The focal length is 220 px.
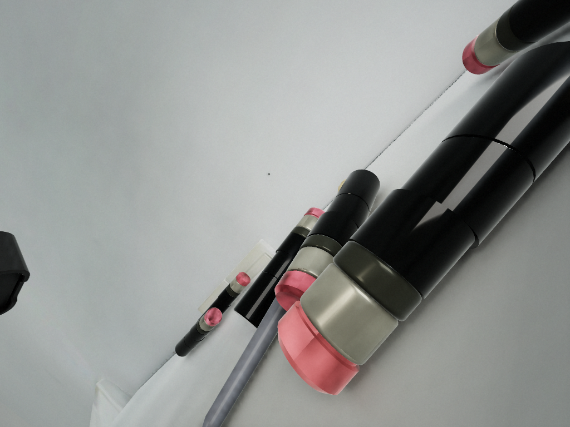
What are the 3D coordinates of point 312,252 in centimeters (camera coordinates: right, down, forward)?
(1.0, 1.4, 7.8)

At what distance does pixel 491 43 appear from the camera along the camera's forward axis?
98 mm

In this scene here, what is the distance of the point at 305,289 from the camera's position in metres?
0.067

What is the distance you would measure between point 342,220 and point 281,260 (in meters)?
0.051

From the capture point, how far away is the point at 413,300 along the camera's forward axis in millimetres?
40

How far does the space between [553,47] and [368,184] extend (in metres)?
0.070

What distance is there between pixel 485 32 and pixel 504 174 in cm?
11.0

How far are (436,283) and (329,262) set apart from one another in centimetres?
3.7

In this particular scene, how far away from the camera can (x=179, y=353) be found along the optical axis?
25.9cm

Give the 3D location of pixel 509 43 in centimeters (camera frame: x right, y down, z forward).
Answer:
(9.4, -7.1, 9.3)

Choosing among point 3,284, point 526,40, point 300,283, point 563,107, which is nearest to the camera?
point 563,107

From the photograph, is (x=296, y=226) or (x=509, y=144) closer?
(x=509, y=144)

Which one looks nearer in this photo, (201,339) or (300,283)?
(300,283)

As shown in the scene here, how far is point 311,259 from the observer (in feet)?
0.247

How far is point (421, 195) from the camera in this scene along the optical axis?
42mm

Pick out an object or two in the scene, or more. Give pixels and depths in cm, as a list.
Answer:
- black lipstick (499, 139): 4.0 cm

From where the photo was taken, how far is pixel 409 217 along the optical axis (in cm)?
4.1

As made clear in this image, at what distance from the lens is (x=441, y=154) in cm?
4.6
